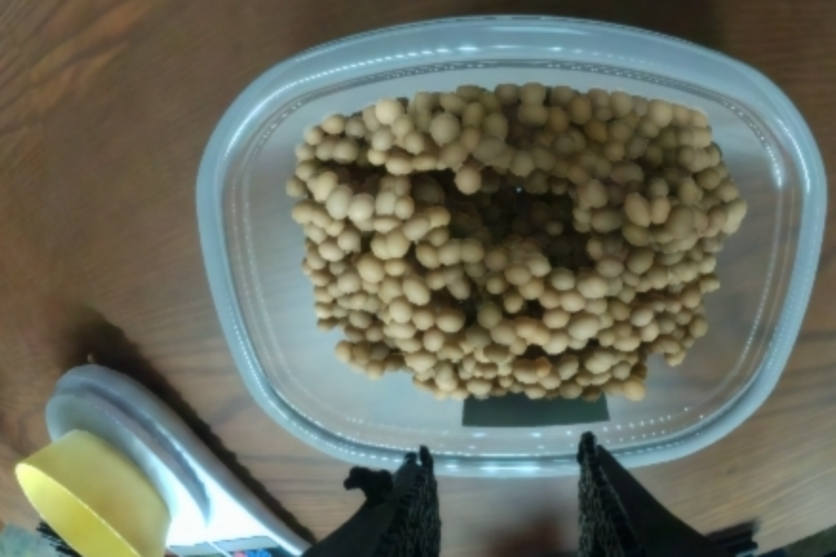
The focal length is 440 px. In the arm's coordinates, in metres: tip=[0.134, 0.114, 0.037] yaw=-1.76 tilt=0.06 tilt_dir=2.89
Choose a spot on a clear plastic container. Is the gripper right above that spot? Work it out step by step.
Clear plastic container: pixel (275, 103)
Going straight down, the gripper lands at: (503, 371)
Gap right in the image: about -0.049 m
Gap up in the image: about 0.081 m
Image right, in the arm's axes = (cos(yaw), sin(yaw)) = (cos(-1.76), sin(-1.76)) = (-0.188, -0.982)
Image up, in the arm's axes = (-sin(yaw), cos(yaw)) = (0.982, -0.188)
Move = gap right * image right + gap up * image up = -0.049 * (-0.188, -0.982) + 0.081 * (0.982, -0.188) = (0.089, 0.033) m
New position = tip + move = (0.134, 0.114) + (0.089, 0.033) = (0.223, 0.147) m
Length of the move = sqrt(0.089^2 + 0.033^2) = 0.095 m
Lined up (within 0.02 m)? 0.095 >= 0.02, so no
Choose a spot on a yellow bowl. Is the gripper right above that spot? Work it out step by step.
Yellow bowl: pixel (113, 515)
Going straight down, the gripper lands at: (503, 371)
Gap right in the image: about -0.207 m
Gap up in the image: about -0.089 m
Image right, in the arm's axes = (cos(yaw), sin(yaw)) = (cos(-1.76), sin(-1.76)) = (-0.188, -0.982)
Image up, in the arm's axes = (-sin(yaw), cos(yaw)) = (0.982, -0.188)
Move = gap right * image right + gap up * image up = -0.207 * (-0.188, -0.982) + (-0.089) * (0.982, -0.188) = (-0.048, 0.220) m
New position = tip + move = (0.134, 0.114) + (-0.048, 0.220) = (0.086, 0.334) m
Length of the move = sqrt((-0.048)^2 + 0.220^2) = 0.225 m
Lined up (within 0.02 m)? 0.225 >= 0.02, so no
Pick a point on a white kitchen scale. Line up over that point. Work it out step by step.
White kitchen scale: pixel (123, 416)
Going straight down, the gripper lands at: (503, 371)
Gap right in the image: about -0.212 m
Gap up in the image: about -0.056 m
Image right, in the arm's axes = (cos(yaw), sin(yaw)) = (cos(-1.76), sin(-1.76)) = (-0.188, -0.982)
Image up, in the arm's axes = (-sin(yaw), cos(yaw)) = (0.982, -0.188)
Move = gap right * image right + gap up * image up = -0.212 * (-0.188, -0.982) + (-0.056) * (0.982, -0.188) = (-0.015, 0.219) m
New position = tip + move = (0.134, 0.114) + (-0.015, 0.219) = (0.119, 0.333) m
Length of the move = sqrt((-0.015)^2 + 0.219^2) = 0.220 m
Lined up to begin with (within 0.02 m)? 0.220 >= 0.02, so no
